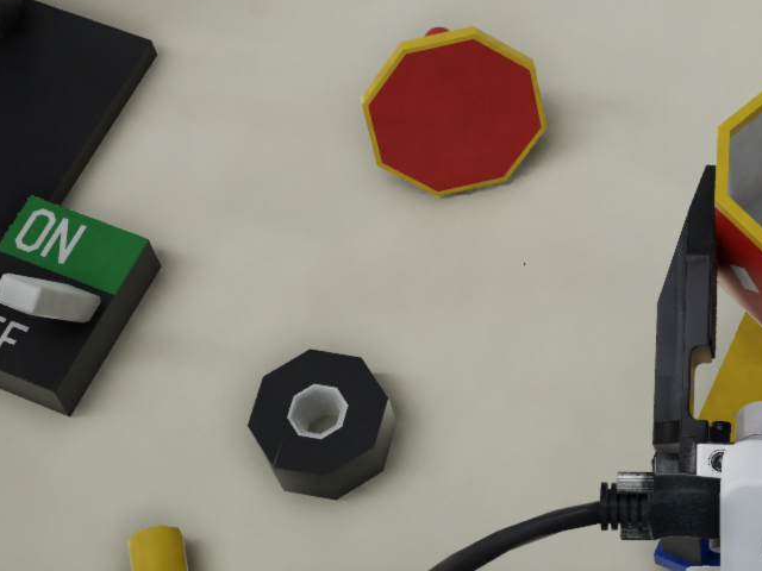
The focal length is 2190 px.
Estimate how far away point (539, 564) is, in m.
0.71
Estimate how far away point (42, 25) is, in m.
0.83
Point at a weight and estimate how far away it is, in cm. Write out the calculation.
Location: (294, 452)
Edge pixels: (286, 362), (361, 485)
Apparent size = √((361 − 286)² + (485 − 362)²) = 144 px
True size ≈ 4.8 cm
Distance from the camera = focal length × true size / apparent size = 2190 × 4.8 / 144 = 73.0 cm
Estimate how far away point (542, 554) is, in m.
0.71
